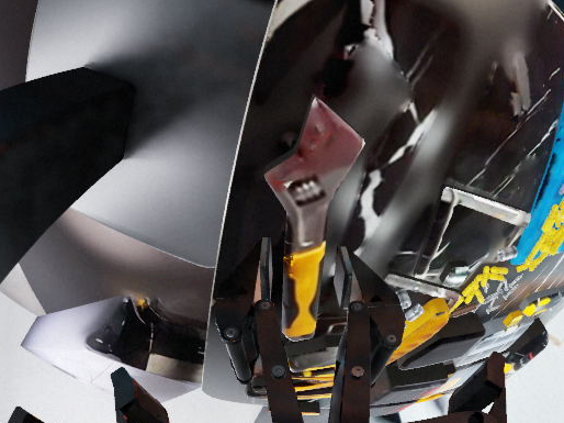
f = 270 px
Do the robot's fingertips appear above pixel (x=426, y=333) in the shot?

yes

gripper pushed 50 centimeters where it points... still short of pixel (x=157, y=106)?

no

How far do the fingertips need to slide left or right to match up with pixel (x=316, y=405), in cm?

3 centimeters to the right

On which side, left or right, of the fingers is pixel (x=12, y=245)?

left

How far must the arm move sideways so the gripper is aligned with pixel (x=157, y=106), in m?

0.23 meters to the left

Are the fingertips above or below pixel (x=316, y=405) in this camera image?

above

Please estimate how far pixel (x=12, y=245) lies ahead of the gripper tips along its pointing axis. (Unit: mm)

about 27 millimeters

